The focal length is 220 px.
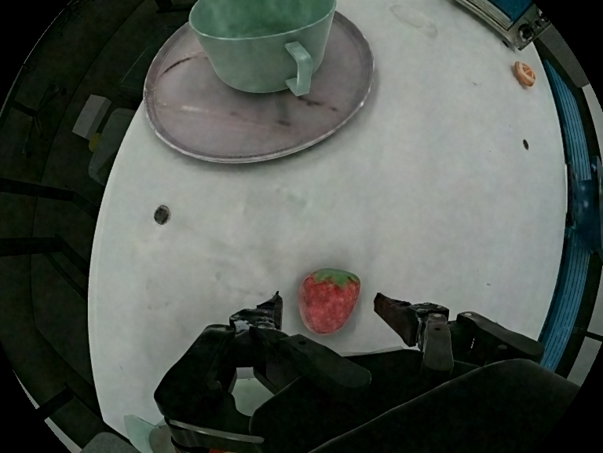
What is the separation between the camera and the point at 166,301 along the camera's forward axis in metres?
0.196

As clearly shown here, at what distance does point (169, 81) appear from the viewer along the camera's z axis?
0.641 ft

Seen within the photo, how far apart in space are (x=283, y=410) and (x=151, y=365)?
26.5 centimetres

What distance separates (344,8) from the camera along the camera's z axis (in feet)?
0.687

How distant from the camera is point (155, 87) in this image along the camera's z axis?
7.67 inches

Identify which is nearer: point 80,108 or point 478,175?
point 478,175

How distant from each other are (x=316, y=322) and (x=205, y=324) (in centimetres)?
11.7

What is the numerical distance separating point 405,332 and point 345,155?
6.38 inches

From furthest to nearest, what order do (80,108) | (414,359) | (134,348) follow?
(80,108) > (134,348) > (414,359)

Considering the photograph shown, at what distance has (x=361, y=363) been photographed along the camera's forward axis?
68 millimetres

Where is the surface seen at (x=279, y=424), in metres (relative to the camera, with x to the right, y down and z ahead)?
(-0.005, 0.049, 0.039)

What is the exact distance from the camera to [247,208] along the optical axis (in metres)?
0.201

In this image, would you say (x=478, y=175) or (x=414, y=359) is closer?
(x=414, y=359)

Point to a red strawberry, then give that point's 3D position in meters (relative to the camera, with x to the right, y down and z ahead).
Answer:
(325, 292), at (0.017, 0.048, 0.157)

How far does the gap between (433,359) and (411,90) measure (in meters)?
0.273

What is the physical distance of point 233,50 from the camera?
0.124 m

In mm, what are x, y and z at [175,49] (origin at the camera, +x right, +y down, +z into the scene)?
(-169, -237, 196)

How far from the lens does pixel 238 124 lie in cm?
19.7
